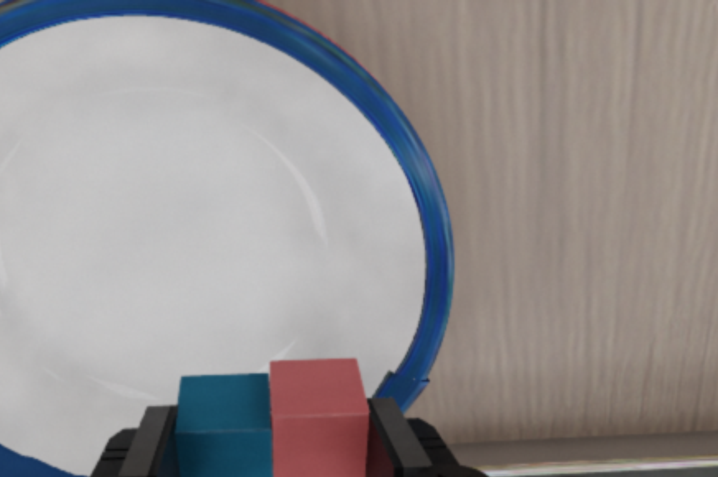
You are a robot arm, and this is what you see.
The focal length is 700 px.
<question>how far should the hand go to the side and up or down to be in front of the spot at pixel 257,55</question>
<answer>0.3 centimetres left and 8.2 centimetres up</answer>
<question>How far forward of the tool tip is the grey tray @ 603,446, along the tool axis?</question>
<answer>8.0 centimetres</answer>
<question>In the gripper frame, how far must I translate up or down so I'm aligned with the spot at pixel 186,254?</question>
<answer>3.5 centimetres up</answer>
